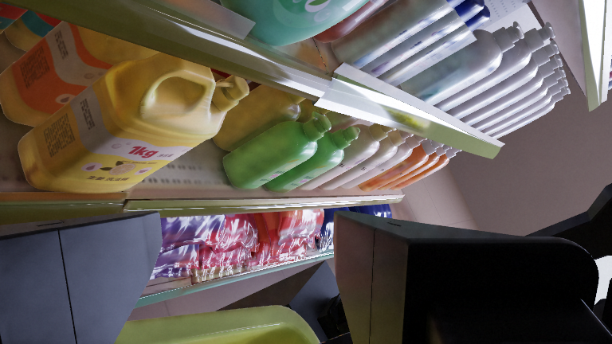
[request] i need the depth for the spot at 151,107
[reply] Approx. 0.548 m.
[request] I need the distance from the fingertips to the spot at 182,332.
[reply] Approx. 0.276 m.
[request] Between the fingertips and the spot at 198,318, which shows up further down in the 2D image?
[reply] The spot at 198,318.
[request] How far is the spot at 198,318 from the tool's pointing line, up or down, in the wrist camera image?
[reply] Down: 0.179 m.
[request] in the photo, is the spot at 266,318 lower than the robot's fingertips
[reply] Yes.
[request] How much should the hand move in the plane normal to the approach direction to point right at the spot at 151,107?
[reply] Left: 0.132 m, down: 0.058 m.
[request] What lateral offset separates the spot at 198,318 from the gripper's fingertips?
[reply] Left: 0.064 m.
